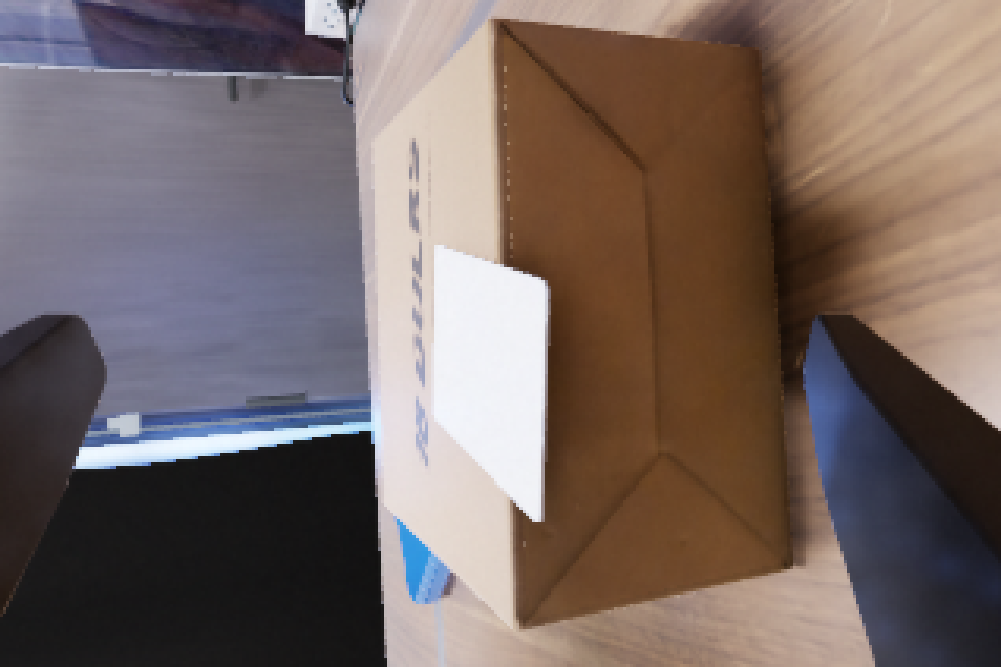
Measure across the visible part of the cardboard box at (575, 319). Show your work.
Physical size ≈ 15.1 cm
Endpoints: (556, 25), (594, 612)
Size in the image = sqrt((594 - 556)^2 + (612 - 25)^2) = 588 px
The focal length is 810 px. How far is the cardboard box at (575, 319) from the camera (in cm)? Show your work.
Depth = focal length * physical size / size in the image = 810 * 15.1 / 588 = 20.8 cm
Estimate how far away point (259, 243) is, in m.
1.934
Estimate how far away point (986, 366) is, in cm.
17.6
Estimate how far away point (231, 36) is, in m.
0.970
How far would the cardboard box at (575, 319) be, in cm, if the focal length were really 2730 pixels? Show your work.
Depth = focal length * physical size / size in the image = 2730 * 15.1 / 588 = 70.1 cm
